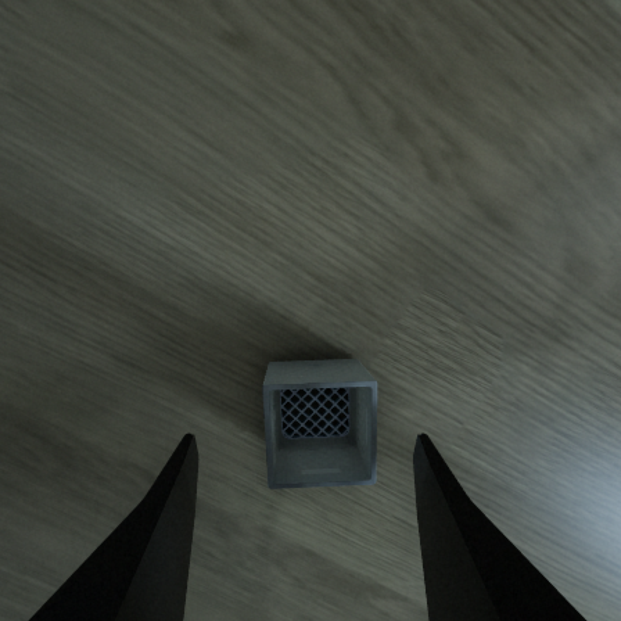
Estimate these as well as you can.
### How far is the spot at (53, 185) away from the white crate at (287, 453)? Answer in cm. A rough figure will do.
roughly 14 centimetres

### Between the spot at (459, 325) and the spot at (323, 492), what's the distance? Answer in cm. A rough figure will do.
I'd say 10 centimetres.

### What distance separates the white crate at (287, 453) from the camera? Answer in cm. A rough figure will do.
Its depth is about 16 centimetres.

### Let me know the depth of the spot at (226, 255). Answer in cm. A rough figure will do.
About 16 centimetres.

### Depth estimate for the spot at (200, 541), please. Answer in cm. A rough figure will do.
17 centimetres from the camera.

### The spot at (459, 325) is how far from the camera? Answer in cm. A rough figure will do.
Estimated at 17 centimetres.

